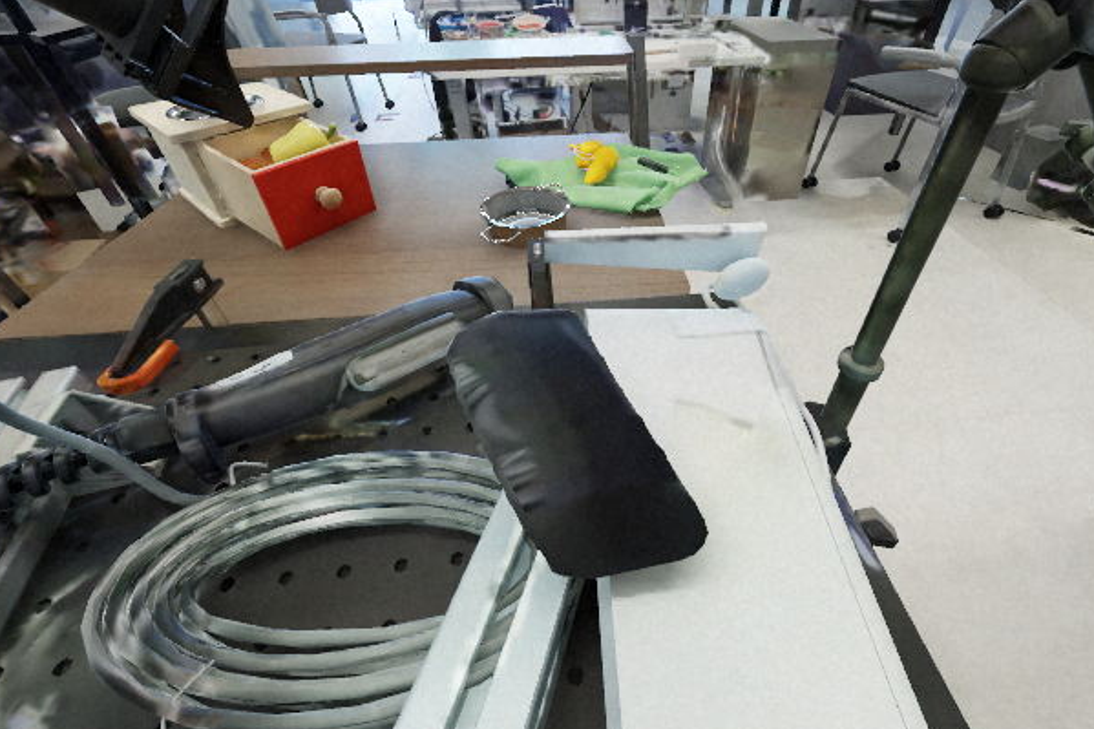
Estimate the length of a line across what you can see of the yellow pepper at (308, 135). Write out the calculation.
Real span ≈ 7.1 cm
Edge pixels: (270, 148), (335, 127)
Apparent span = √((335 − 270)² + (148 − 127)²) = 68 px
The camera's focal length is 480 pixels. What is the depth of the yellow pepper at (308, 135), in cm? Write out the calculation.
Depth = focal length × real span / apparent span = 480 × 7.1 / 68 = 50.1 cm
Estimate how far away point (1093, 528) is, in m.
0.985
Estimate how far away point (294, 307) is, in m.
0.441
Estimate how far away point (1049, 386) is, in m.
1.282
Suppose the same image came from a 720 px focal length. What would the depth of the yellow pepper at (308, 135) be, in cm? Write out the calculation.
Depth = focal length × real span / apparent span = 720 × 7.1 / 68 = 75.2 cm
